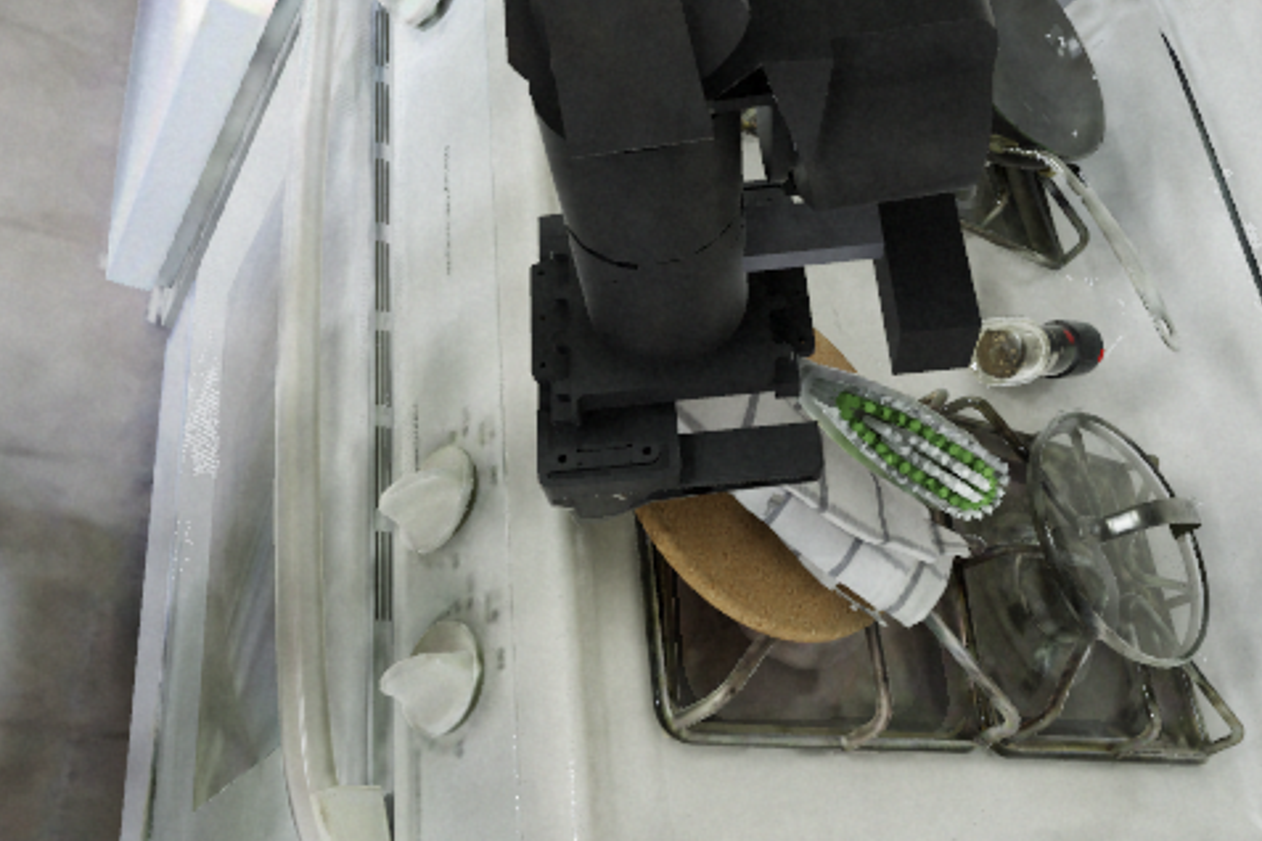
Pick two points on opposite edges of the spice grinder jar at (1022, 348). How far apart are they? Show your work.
Real span ~ 4.5 cm
Edge pixels: (1022, 314), (1022, 382)
Apparent span = 382 - 314 = 68 px
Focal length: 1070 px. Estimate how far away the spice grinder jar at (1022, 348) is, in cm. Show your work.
Depth = focal length * real span / apparent span = 1070 * 4.5 / 68 = 70.8 cm
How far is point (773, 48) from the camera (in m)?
0.26
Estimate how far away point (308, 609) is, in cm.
52.5
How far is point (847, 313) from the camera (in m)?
0.67
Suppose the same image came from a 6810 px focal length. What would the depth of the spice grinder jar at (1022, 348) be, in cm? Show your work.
Depth = focal length * real span / apparent span = 6810 * 4.5 / 68 = 450.7 cm
